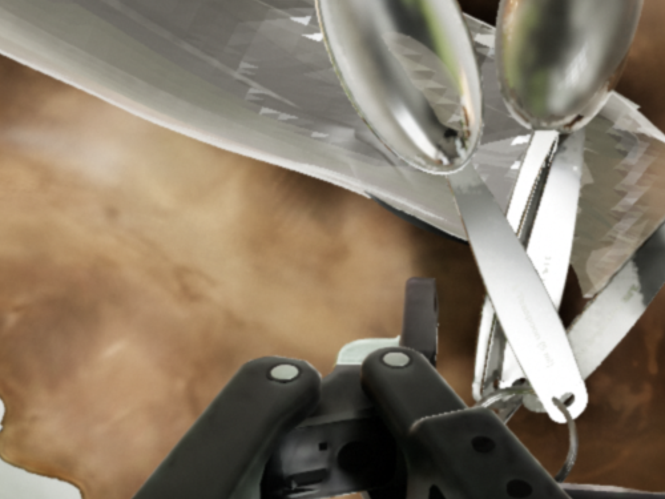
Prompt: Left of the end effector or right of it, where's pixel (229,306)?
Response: left

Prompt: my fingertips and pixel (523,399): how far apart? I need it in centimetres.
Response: 3

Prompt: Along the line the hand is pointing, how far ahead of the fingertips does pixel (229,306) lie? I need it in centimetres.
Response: 1

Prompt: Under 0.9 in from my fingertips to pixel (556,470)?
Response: no

